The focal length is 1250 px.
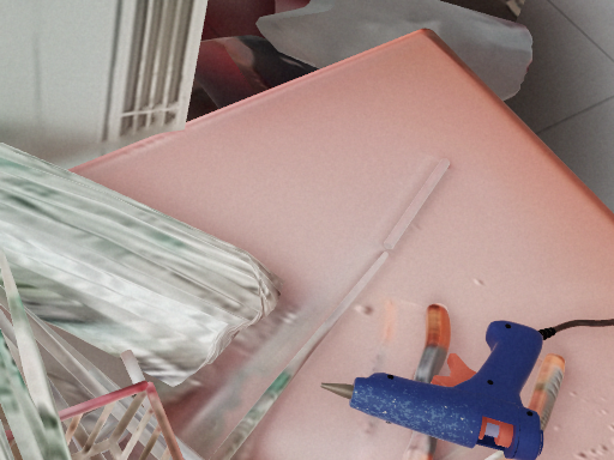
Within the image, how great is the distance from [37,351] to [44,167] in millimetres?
175

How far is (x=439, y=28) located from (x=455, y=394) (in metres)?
0.555

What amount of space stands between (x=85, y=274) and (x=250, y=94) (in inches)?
19.16

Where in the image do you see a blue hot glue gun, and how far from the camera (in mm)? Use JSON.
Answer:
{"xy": [471, 405], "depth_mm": 698}

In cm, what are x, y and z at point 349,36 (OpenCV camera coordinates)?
(3.9, -17.6, 113.8)

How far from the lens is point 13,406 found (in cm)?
57.2

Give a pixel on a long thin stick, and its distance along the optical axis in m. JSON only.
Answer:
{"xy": [270, 393], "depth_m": 0.717}

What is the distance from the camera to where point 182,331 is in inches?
27.18

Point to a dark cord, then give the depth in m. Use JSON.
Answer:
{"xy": [597, 321], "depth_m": 0.791}

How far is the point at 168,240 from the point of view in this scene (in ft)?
2.387

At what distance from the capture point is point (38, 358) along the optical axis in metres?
0.596

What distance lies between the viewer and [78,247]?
705 millimetres

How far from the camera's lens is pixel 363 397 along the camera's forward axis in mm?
694

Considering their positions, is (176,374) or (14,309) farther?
(176,374)

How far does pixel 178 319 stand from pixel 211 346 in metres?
0.025

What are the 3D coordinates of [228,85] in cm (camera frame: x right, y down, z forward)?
(-7.4, -13.7, 118.3)

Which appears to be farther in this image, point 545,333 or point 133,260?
point 545,333

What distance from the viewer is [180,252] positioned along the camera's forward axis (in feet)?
2.386

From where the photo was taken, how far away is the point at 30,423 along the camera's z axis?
574 millimetres

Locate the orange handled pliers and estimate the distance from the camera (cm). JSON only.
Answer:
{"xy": [432, 361], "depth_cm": 74.6}
